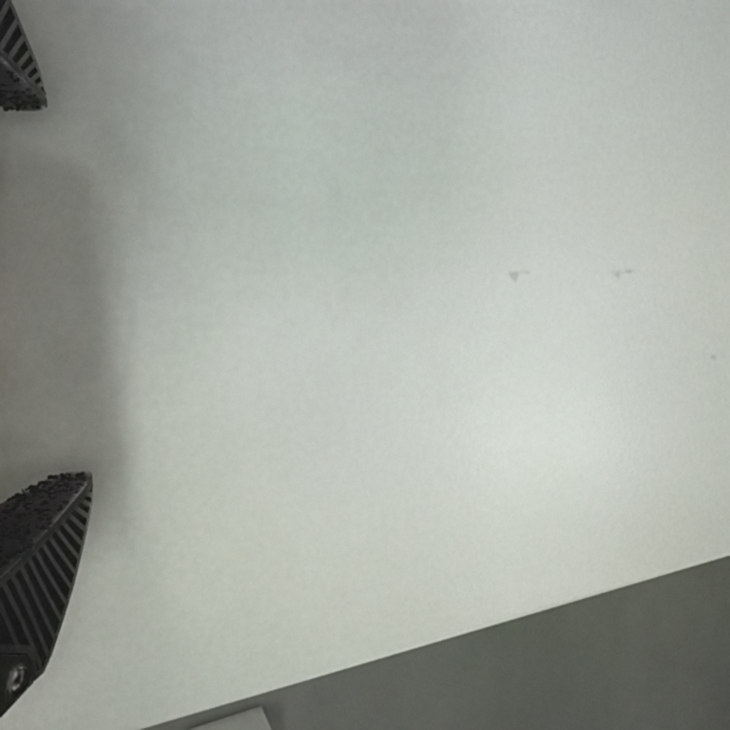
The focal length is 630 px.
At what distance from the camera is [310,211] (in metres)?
0.204

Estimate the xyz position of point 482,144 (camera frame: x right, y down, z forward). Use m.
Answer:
(0.042, -0.079, 0.226)

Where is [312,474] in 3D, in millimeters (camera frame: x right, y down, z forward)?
(-18, 37, 212)

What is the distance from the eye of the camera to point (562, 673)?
1.309 m

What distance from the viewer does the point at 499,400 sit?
23.8 centimetres

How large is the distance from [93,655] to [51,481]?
0.203 feet

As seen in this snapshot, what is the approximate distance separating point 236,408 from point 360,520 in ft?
0.197

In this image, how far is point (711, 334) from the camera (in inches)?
10.95

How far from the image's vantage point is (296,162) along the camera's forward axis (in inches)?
7.89

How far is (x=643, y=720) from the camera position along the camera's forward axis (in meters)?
1.415

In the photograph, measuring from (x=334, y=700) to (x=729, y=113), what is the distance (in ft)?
3.617

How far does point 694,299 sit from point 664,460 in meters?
0.070

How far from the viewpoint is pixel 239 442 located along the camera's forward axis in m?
0.202

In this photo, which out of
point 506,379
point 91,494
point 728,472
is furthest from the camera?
point 728,472

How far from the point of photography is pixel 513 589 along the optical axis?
249mm

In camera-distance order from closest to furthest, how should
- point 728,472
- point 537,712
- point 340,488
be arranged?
point 340,488, point 728,472, point 537,712

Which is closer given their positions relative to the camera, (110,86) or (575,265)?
(110,86)

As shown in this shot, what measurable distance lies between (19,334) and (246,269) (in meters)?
0.066

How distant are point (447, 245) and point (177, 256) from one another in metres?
0.093

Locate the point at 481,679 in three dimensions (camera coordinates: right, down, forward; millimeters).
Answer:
(226, 609, 1227)

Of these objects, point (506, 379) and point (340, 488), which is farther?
point (506, 379)

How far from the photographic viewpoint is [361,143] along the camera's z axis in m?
0.208

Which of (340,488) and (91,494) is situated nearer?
(91,494)
